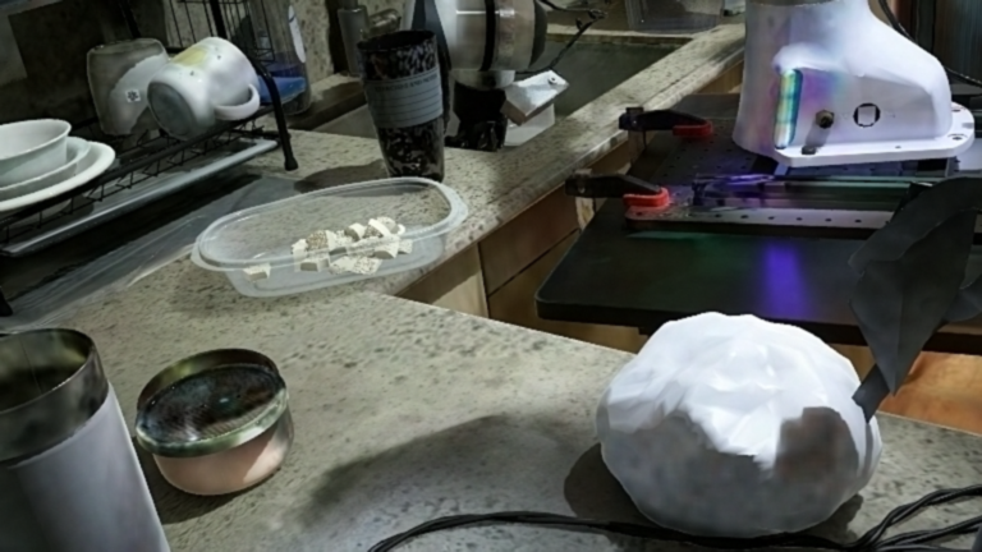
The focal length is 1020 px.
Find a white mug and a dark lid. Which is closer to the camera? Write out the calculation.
White mug: at (196, 84), depth ≈ 115.6 cm
Dark lid: at (194, 415), depth ≈ 67.6 cm
Compare the depths: 67.6 < 115.6
Closer: dark lid
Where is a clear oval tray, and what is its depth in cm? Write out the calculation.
Pixel: (262, 230)
Opposite edges: (197, 264), (467, 208)
Apparent span = √((467 - 197)² + (264 - 208)²) = 276 px
True span ≈ 25.4 cm
Depth = focal length · true span / apparent span = 1020 · 25.4 / 276 = 93.9 cm
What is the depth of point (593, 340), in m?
1.331
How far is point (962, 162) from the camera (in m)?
0.996
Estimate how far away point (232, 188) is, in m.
1.231
